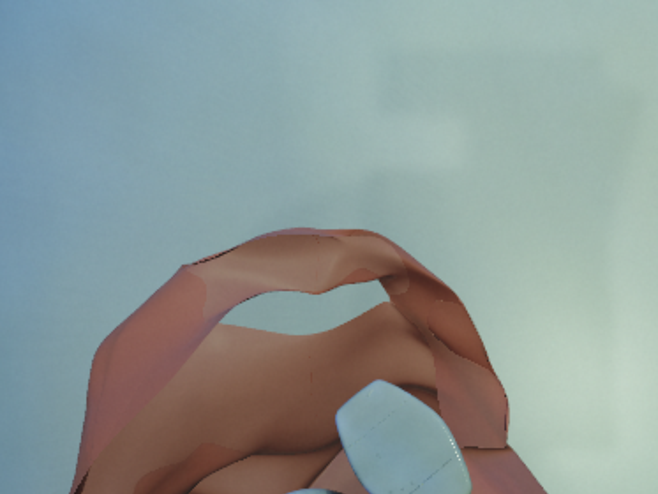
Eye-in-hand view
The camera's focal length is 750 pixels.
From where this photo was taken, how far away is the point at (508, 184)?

Approximately 38.2 cm.

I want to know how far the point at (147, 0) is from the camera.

Approximately 45.8 cm.

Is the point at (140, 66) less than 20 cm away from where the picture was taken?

No.

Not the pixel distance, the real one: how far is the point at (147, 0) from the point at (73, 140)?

Approximately 9.6 cm.

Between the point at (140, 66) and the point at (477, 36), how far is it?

Approximately 18.8 cm.

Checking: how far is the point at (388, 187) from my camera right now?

Approximately 39.0 cm.

